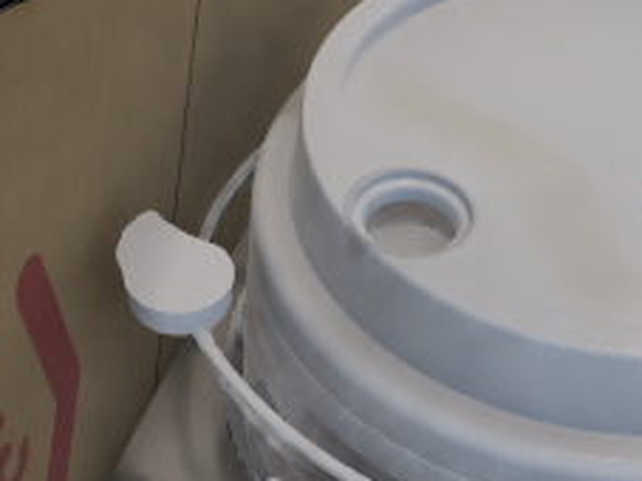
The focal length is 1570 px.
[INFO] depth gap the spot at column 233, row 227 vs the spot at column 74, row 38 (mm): 78
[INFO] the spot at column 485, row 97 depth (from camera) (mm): 198
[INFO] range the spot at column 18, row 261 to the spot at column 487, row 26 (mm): 74
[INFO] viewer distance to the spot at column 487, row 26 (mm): 208
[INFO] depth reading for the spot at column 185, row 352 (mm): 236
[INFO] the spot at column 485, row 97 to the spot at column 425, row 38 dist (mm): 14
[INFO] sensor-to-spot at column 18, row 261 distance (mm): 169
